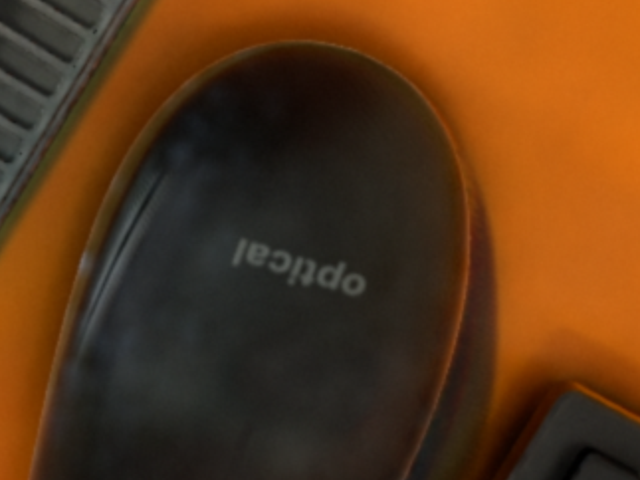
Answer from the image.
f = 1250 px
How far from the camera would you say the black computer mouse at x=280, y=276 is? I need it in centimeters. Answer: approx. 18.1 centimeters
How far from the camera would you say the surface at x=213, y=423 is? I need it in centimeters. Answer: approx. 18.2 centimeters
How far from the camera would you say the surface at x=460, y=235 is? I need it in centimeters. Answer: approx. 19.7 centimeters
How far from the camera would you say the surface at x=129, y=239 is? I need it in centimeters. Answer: approx. 18.7 centimeters
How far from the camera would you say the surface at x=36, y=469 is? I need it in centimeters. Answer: approx. 20.4 centimeters
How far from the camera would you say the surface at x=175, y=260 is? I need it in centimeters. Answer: approx. 18.2 centimeters
